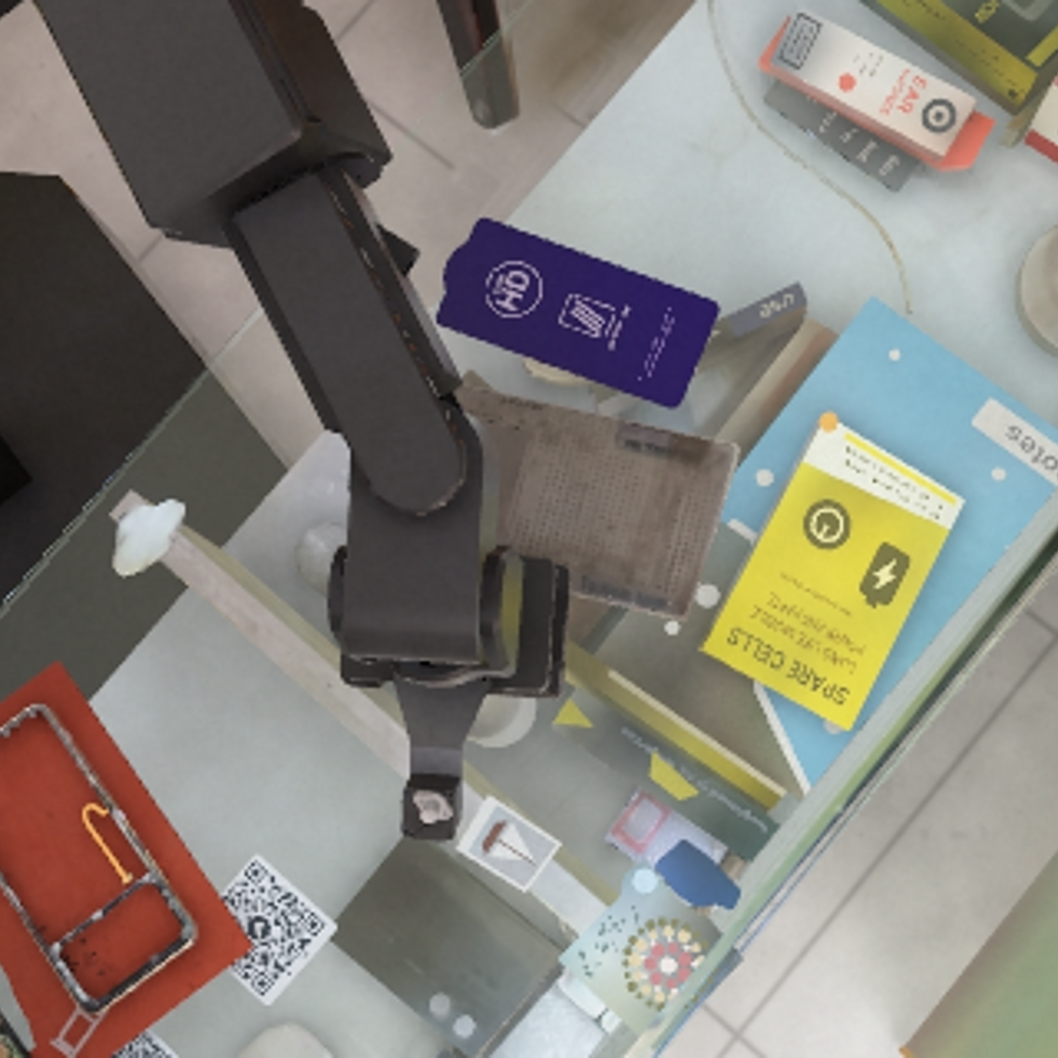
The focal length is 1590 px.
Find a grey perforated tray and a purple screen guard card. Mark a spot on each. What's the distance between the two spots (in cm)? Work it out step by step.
Grey perforated tray: pixel (590, 484), depth ≈ 91.8 cm
Purple screen guard card: pixel (487, 276), depth ≈ 95.4 cm
Gap in the image plane ≈ 14.0 cm
Depth gap = 95.4 − 91.8 = 3.6 cm
Distance = √(gap in the image plane² + depth gap²) = √(14.0² + 3.6²) = 14.5 cm
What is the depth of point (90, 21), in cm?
65.5
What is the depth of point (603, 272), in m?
0.948
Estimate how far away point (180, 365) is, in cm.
179.1
